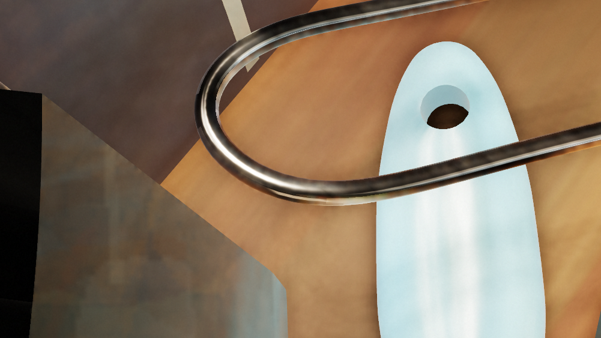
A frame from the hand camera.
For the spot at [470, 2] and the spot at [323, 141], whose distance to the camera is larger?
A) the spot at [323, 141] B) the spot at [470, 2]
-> A
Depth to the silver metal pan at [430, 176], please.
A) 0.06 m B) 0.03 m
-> A
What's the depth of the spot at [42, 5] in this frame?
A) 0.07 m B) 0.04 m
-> A
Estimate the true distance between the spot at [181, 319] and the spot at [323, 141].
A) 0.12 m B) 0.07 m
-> B
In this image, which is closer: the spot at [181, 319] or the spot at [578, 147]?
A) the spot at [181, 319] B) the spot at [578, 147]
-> A
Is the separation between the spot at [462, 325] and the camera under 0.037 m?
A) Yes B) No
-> B
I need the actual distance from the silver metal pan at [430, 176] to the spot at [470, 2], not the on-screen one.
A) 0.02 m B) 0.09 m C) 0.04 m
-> A
